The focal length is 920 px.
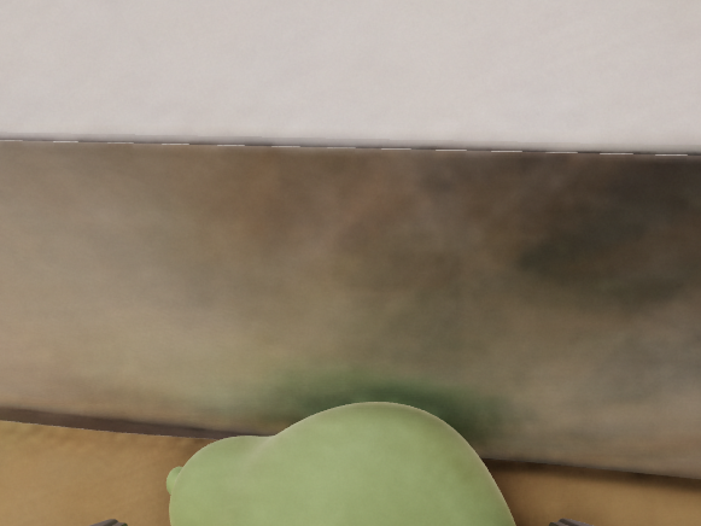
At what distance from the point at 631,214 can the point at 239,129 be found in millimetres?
30

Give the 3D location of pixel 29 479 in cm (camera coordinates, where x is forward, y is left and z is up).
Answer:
(16.7, 5.8, -3.9)

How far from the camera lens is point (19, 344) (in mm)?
133

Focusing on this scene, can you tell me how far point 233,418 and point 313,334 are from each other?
0.169ft

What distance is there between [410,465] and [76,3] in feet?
0.22

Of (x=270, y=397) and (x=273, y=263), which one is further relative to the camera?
(x=270, y=397)

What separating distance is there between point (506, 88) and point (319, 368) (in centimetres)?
6.2

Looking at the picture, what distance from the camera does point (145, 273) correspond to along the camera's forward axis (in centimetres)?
9.8

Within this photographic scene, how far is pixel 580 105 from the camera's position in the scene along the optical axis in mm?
64

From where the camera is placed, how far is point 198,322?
111mm

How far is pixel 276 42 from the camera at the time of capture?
72mm

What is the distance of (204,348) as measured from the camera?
0.394ft

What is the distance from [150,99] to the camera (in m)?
0.07

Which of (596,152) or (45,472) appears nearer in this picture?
(596,152)

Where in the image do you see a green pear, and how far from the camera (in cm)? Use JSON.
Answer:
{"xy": [346, 506], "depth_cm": 11.1}

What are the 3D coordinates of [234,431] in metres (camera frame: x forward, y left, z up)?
(0.164, 0.021, -0.030)

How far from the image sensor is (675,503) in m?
0.14

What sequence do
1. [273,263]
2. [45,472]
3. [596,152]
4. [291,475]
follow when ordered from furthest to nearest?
[45,472] → [291,475] → [273,263] → [596,152]
